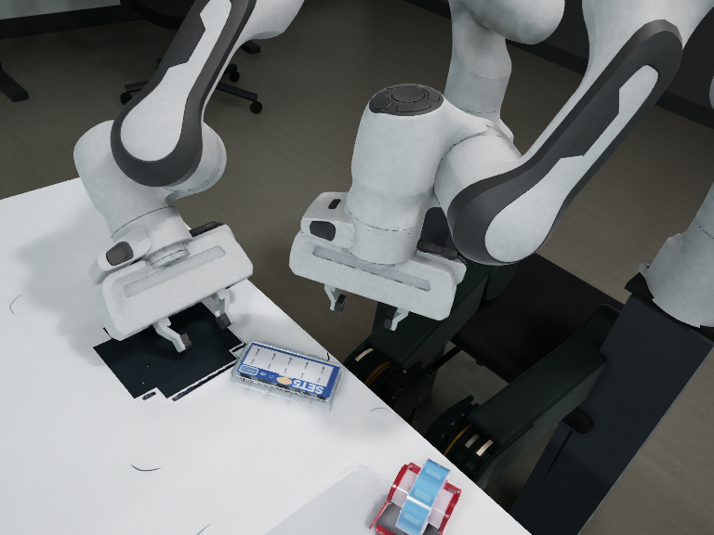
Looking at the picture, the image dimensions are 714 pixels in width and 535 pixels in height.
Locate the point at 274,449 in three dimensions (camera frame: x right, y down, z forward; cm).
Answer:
(-9.3, 20.6, 69.1)

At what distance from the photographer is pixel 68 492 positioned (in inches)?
24.46

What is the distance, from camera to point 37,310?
2.643ft

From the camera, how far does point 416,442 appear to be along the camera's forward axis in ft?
2.370

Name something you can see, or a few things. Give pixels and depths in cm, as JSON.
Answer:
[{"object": "tape", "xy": [421, 494], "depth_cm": 58.5}]

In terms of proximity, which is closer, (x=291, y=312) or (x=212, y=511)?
(x=212, y=511)

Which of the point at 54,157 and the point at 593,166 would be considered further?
the point at 54,157

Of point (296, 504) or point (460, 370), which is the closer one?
point (296, 504)

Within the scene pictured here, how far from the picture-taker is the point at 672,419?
177.7 centimetres

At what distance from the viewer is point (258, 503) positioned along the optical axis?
2.094ft

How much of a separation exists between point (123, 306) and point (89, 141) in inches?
8.16

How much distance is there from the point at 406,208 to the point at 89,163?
15.78 inches

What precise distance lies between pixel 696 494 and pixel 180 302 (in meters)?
1.485

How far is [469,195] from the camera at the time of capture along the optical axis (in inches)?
21.97

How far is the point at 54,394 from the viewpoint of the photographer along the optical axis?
2.328ft

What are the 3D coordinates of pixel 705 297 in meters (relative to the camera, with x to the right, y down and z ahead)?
(0.527, 0.046, 0.924)

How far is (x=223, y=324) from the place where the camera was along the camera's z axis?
0.794m

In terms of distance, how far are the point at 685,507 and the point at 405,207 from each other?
4.564 feet
